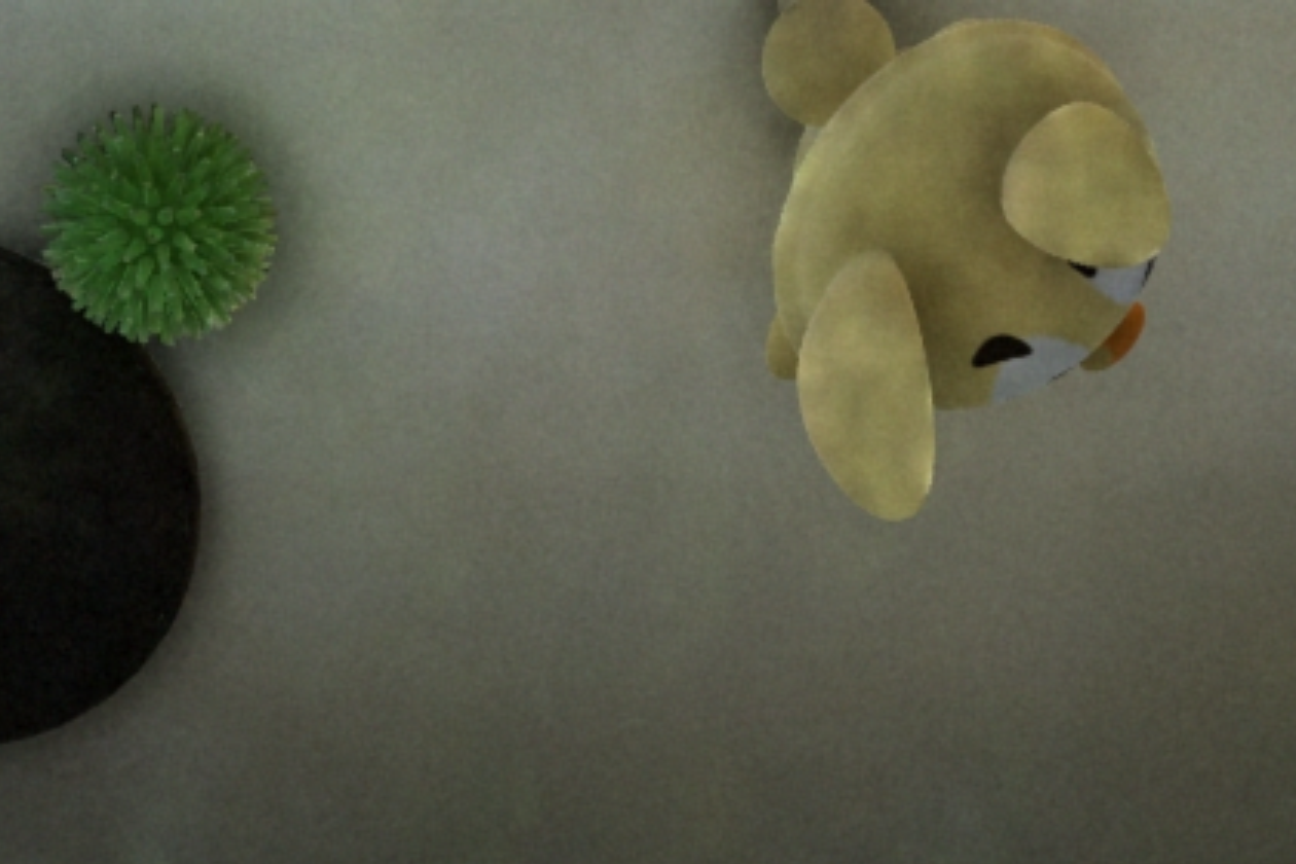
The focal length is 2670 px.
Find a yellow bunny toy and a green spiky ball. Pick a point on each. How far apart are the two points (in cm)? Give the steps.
Yellow bunny toy: at (924, 168), depth ~ 37.0 cm
Green spiky ball: at (140, 211), depth ~ 43.4 cm
Difference across the image ~ 11.8 cm
Depth difference = 43.4 - 37.0 = 6.4 cm
Straight-line distance = sqrt(difference across the image**2 + depth difference**2) = sqrt(11.8**2 + 6.4**2) = 13.4 cm
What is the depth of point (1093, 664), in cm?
48.9
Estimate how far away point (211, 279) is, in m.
0.443
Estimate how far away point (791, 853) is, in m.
0.503
